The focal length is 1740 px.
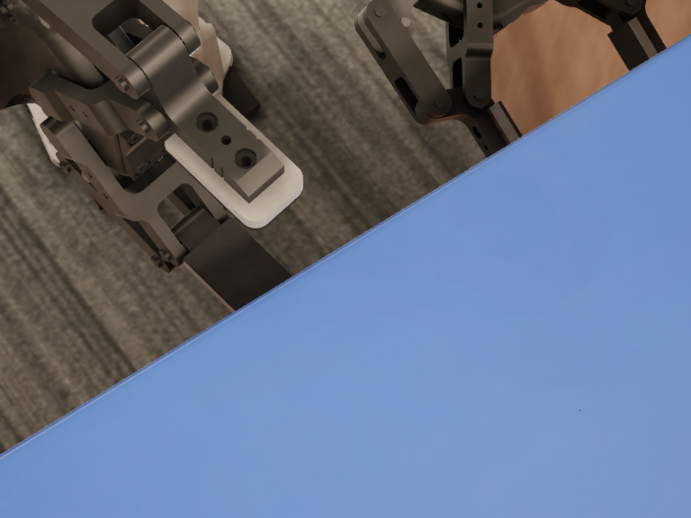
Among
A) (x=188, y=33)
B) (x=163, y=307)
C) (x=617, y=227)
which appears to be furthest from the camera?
(x=163, y=307)

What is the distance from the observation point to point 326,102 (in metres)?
1.561

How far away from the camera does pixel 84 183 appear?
62.0 centimetres

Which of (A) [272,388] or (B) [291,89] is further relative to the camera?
(B) [291,89]

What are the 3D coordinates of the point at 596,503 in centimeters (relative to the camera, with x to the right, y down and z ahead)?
(7.1, 6.9, 49.4)

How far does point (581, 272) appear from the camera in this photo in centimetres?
51.9

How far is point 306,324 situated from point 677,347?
0.109 metres

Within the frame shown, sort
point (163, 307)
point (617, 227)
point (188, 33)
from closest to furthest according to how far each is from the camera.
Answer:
point (188, 33) < point (617, 227) < point (163, 307)

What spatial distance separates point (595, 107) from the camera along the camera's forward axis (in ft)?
1.768

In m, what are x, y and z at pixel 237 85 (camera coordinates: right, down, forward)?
(-0.096, -0.154, 1.551)

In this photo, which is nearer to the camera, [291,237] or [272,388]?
[272,388]

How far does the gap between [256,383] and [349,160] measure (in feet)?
3.435

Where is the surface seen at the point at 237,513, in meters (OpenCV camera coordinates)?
(-0.030, 0.072, 0.489)

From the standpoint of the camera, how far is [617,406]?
0.505 meters

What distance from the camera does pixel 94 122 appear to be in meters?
0.523

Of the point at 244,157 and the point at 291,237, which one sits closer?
the point at 244,157

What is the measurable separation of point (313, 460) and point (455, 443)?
0.041m

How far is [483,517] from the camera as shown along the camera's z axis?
491 millimetres

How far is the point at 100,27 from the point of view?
0.497 m

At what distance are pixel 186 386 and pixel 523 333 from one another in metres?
0.099

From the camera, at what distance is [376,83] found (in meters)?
1.570

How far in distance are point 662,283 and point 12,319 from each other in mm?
1030

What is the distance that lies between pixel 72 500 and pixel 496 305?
135 mm
